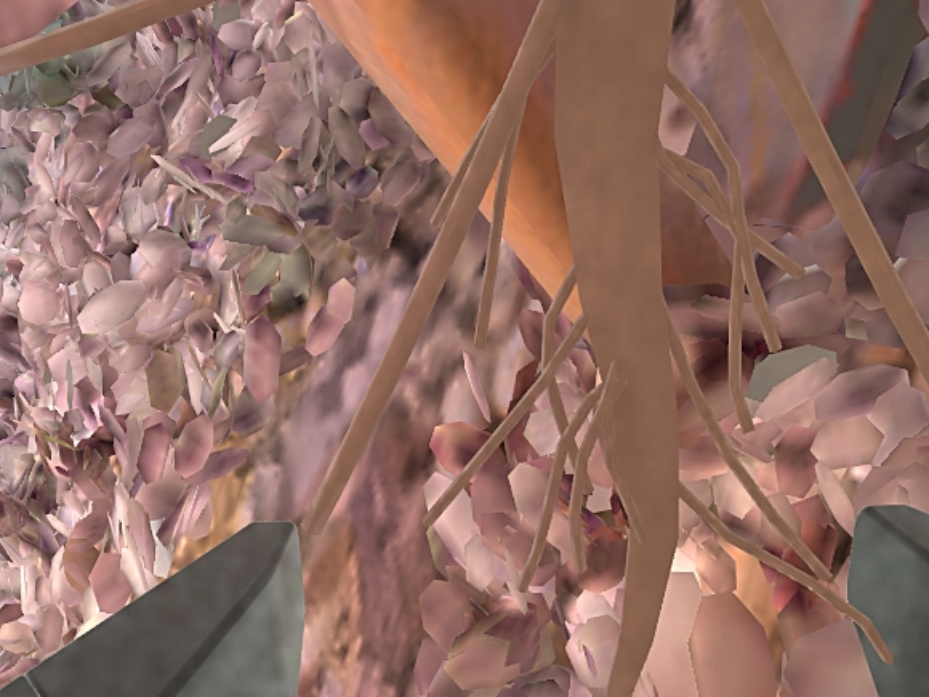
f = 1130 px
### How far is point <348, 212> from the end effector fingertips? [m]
Roughly 0.186 m.

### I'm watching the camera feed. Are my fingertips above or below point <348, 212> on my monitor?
The fingertips appear below point <348, 212> in the image.

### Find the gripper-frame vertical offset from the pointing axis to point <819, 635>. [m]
You'd move 0.036 m down.

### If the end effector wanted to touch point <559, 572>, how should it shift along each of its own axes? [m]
Go 0.008 m right, 0.052 m down and 0.087 m forward.

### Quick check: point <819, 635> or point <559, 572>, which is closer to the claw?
Closest is point <819, 635>.

